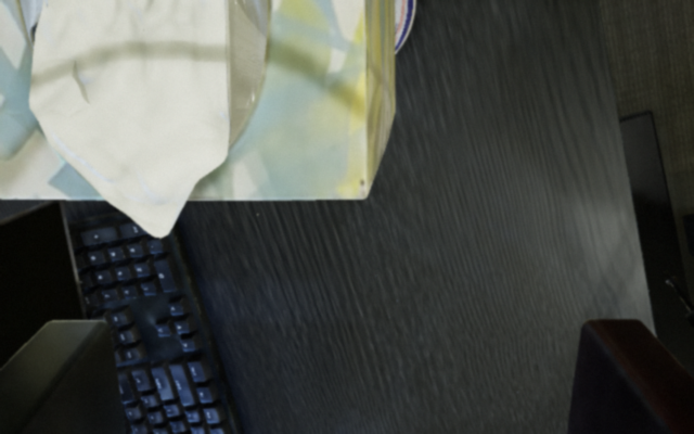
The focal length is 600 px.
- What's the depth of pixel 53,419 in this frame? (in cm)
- 6.3 centimetres or so.
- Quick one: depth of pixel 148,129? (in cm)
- The depth is 15.7 centimetres.
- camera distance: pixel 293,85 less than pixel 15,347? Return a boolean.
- True
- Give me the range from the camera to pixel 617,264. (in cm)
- Depth: 49.8 centimetres.
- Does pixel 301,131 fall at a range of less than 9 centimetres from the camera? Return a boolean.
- False
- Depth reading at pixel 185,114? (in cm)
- It's about 15.9 centimetres away.
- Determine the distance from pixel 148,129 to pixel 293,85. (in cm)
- 4.0 centimetres
